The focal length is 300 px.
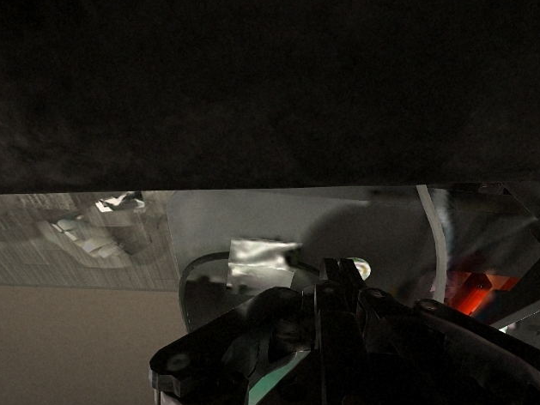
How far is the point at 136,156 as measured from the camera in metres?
0.095

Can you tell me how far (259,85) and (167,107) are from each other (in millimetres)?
27

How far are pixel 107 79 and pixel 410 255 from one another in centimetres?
16.6

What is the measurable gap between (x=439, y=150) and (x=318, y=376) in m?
0.073

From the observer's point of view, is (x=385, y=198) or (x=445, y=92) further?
(x=385, y=198)

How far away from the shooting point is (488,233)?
156mm

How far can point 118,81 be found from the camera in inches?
3.19

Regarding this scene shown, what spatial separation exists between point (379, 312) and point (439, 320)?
0.92 inches

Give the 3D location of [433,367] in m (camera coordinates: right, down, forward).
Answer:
(0.043, 0.043, 0.075)

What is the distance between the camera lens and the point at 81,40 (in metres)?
0.076

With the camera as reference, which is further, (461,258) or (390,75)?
(461,258)

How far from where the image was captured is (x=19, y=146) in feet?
0.314

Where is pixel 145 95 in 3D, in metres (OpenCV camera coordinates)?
(-0.033, -0.029, 0.083)

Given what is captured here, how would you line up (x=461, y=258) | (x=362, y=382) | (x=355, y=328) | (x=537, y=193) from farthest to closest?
(x=461, y=258) → (x=537, y=193) → (x=355, y=328) → (x=362, y=382)

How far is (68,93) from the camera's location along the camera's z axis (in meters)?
0.084

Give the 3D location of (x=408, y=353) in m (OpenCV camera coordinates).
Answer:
(0.039, 0.042, 0.080)

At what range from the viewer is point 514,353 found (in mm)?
87

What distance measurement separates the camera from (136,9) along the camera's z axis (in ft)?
0.233

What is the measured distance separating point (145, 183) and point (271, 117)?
0.048m

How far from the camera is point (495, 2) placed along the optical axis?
0.212 feet

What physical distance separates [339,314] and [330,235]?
0.076 metres

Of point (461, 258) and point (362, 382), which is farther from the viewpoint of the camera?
point (461, 258)

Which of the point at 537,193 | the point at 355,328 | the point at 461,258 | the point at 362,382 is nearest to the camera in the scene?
the point at 362,382
